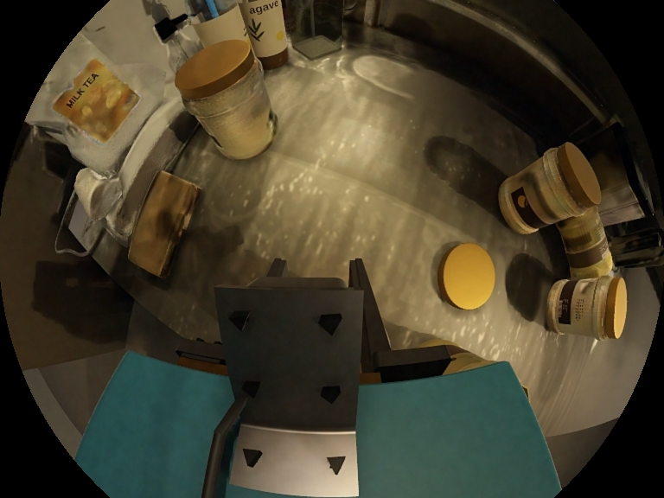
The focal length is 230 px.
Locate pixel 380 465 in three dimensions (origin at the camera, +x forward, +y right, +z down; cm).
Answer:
(3.4, 1.1, 4.8)

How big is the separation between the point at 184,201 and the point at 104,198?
0.132 meters

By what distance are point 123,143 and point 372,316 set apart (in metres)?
0.421

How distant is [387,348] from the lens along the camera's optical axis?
7.7cm

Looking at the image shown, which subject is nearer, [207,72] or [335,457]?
[335,457]

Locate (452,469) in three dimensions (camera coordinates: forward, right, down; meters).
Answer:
(0.030, 0.027, 0.050)

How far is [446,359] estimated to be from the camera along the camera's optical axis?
6.4 centimetres

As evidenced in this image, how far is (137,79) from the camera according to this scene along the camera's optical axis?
195mm

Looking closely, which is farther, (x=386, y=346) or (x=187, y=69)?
(x=187, y=69)

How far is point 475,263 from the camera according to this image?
26.9 centimetres

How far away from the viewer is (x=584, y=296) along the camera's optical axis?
19.1cm

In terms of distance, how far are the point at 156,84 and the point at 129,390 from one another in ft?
1.449

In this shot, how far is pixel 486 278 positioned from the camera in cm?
26.6

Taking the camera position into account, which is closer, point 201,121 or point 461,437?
point 461,437

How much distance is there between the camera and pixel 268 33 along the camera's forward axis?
0.250 m

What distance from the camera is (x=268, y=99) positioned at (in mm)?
242

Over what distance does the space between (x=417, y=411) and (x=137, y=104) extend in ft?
1.516

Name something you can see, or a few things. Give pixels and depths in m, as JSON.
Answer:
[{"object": "cream jar", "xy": [526, 198], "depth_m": 0.232}, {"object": "lidded jar", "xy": [578, 300], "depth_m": 0.200}, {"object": "beige powder jar", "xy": [238, 124], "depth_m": 0.225}, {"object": "yellowish jar", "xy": [590, 233], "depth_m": 0.204}, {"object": "milk tea bag", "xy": [137, 92], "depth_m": 0.207}]
